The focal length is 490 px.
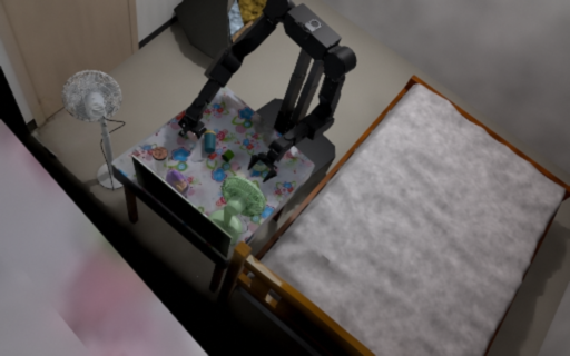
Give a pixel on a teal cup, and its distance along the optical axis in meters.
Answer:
(207,146), 2.546 meters

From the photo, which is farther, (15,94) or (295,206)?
(295,206)

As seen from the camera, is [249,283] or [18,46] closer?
[249,283]

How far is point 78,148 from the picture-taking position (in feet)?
10.682

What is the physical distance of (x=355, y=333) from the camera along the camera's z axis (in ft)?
8.320

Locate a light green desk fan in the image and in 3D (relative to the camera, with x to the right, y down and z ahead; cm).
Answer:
(234, 193), at (-22.8, 6.8, 221.7)

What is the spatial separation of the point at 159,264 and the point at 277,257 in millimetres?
821

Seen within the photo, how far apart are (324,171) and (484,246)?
1155 millimetres

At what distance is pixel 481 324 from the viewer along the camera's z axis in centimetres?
271.5

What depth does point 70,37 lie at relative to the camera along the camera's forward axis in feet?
9.850

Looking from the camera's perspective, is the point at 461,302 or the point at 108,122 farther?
the point at 108,122

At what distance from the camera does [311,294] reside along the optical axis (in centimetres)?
256.2

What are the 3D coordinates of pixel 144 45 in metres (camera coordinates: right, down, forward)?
(-1.076, -1.016, 3.763)

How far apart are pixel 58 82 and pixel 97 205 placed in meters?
0.835

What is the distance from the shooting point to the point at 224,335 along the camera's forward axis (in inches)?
113.75

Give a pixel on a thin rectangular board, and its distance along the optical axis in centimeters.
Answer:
[187, 211], 222.4 centimeters

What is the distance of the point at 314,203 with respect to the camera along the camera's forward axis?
2.880 meters

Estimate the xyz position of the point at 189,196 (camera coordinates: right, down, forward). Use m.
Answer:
(-0.474, 0.092, 2.456)

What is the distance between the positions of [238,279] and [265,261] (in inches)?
8.11

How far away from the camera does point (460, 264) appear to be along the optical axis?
2877 millimetres
